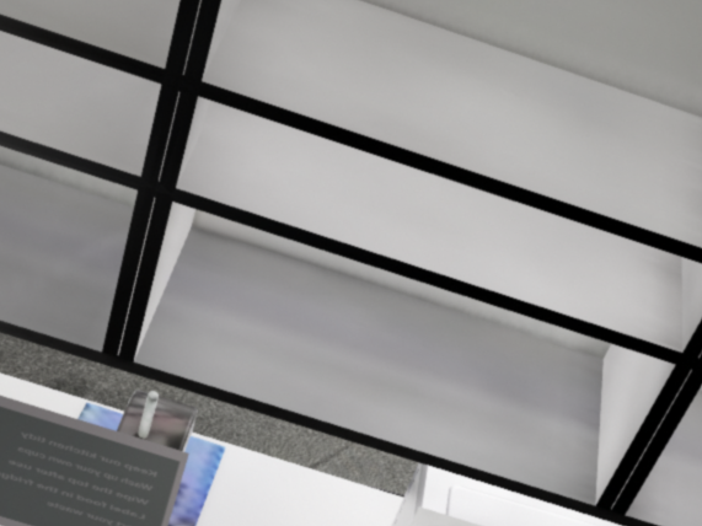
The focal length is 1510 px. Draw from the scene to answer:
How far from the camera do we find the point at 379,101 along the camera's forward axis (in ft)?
5.050

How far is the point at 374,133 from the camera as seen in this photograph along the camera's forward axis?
1493 millimetres

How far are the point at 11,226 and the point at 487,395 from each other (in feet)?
1.999

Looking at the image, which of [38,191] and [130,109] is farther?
[38,191]

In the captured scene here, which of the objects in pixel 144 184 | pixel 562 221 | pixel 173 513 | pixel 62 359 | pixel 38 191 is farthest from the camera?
pixel 62 359

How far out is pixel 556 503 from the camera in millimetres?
1747

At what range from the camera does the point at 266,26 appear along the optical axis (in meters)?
1.588

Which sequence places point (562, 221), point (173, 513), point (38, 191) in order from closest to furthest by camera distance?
1. point (562, 221)
2. point (38, 191)
3. point (173, 513)

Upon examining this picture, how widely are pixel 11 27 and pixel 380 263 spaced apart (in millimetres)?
433

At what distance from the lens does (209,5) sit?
142.9cm

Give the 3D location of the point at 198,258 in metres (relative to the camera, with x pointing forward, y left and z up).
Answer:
(1.885, 0.189, 0.005)

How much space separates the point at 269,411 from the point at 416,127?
40.4 cm

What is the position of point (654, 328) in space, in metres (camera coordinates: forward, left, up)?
(1.601, -0.326, -0.070)

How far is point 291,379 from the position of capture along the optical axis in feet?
5.795

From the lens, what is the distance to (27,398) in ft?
8.387

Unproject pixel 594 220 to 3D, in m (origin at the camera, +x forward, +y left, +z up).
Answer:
(1.500, -0.244, 0.043)

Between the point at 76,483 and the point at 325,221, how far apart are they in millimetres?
520

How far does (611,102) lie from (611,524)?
89.1 centimetres

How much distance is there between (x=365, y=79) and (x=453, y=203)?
0.631ft

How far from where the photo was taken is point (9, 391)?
2.558 m

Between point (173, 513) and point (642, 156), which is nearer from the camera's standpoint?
point (642, 156)

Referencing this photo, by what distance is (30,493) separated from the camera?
1.888 meters

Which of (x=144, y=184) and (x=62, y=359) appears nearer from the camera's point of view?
(x=144, y=184)
